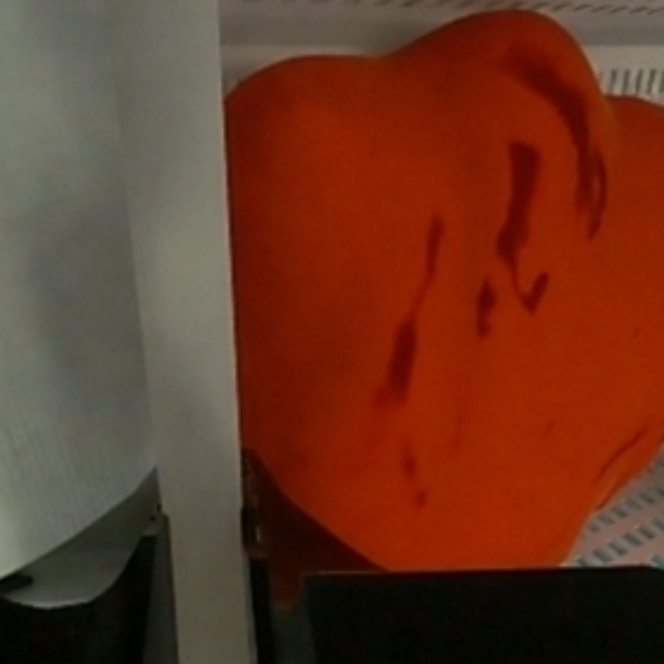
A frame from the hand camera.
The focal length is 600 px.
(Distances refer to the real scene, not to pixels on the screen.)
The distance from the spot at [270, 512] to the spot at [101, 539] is 2.7 centimetres.
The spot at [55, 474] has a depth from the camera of 23.4 centimetres.
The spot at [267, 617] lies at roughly 7.2 centimetres from the camera.
